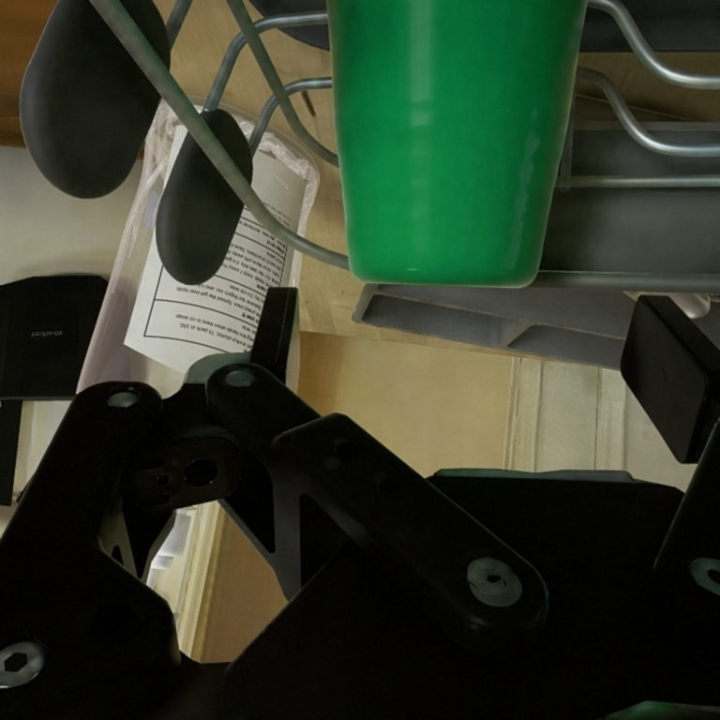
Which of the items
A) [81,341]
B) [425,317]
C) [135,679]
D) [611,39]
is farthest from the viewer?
[81,341]

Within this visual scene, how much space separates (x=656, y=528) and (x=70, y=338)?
2016 millimetres

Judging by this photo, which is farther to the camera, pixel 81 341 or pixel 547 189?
pixel 81 341

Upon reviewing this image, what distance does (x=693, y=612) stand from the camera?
74 millimetres

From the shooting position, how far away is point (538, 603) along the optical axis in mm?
73

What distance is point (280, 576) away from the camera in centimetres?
11.1

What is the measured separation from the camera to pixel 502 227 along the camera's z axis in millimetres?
182

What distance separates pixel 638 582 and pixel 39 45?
6.29 inches

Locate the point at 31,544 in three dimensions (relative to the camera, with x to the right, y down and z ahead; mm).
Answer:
(-40, 22, 83)

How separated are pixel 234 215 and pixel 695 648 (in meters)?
0.200

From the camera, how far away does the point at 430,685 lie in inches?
2.78

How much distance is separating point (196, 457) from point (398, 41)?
0.120 metres

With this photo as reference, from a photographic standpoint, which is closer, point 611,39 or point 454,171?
point 454,171

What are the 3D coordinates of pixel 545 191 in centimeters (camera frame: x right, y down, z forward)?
(5.2, -4.7, 19.0)

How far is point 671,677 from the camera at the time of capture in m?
0.072

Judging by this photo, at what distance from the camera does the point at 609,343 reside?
551 millimetres

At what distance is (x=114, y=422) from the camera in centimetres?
10.4
